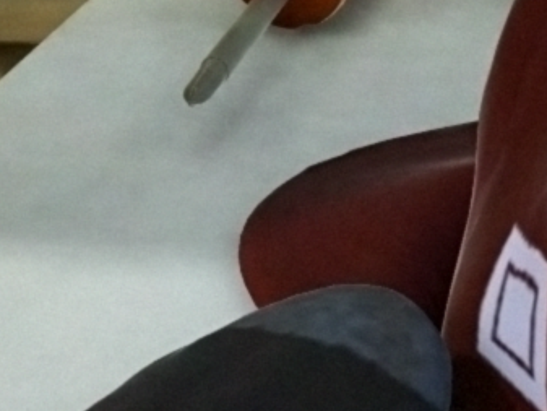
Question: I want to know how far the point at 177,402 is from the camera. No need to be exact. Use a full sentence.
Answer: In this image, the depth of the point at 177,402 is roughly 44 cm.

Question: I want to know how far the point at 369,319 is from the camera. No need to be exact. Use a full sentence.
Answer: In this image, the depth of the point at 369,319 is roughly 44 cm.

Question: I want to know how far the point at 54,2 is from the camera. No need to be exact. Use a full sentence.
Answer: In this image, the depth of the point at 54,2 is roughly 114 cm.

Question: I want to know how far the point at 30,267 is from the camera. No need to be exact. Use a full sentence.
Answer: In this image, the depth of the point at 30,267 is roughly 54 cm.

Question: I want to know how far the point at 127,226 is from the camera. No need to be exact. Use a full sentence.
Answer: In this image, the depth of the point at 127,226 is roughly 56 cm.

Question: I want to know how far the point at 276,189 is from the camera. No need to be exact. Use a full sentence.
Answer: In this image, the depth of the point at 276,189 is roughly 57 cm.

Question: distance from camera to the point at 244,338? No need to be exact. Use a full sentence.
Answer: Measured from the camera, the point at 244,338 is 45 cm away.

